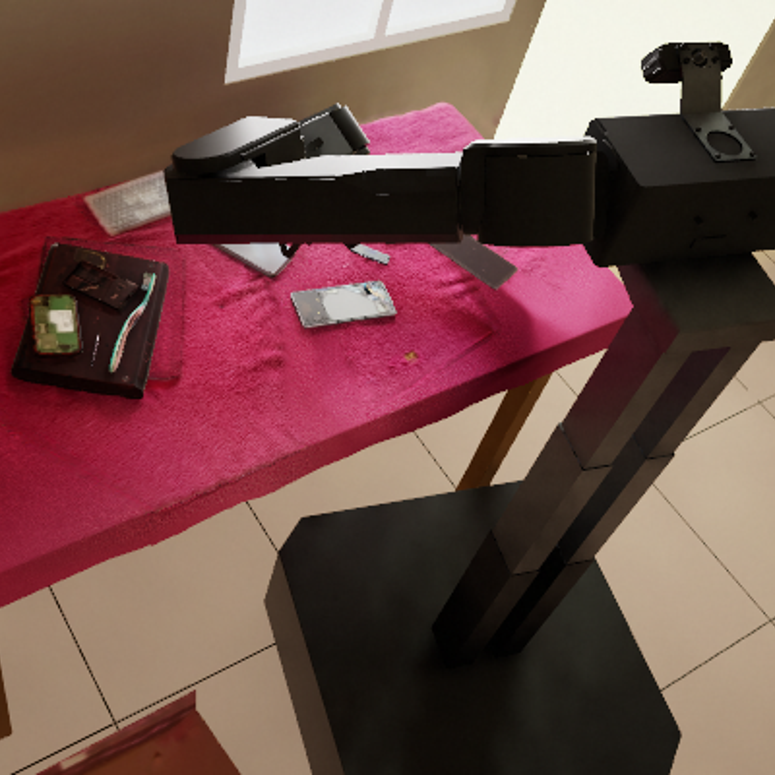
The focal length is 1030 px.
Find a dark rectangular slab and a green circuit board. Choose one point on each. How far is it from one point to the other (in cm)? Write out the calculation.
Dark rectangular slab: at (138, 341), depth ≈ 146.2 cm
Green circuit board: at (51, 334), depth ≈ 143.0 cm
Gap in the image plane ≈ 11.6 cm
Depth gap = 146.2 - 143.0 = 3.2 cm
Straight-line distance = √(gap in the image plane² + depth gap²) = √(11.6² + 3.2²) = 12.0 cm
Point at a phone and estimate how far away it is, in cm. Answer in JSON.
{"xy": [318, 307], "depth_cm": 158.5}
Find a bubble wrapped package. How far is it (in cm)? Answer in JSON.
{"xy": [128, 198], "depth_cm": 165.6}
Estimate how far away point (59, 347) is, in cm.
142.0
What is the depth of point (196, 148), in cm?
116.3
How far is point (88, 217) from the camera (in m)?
1.63
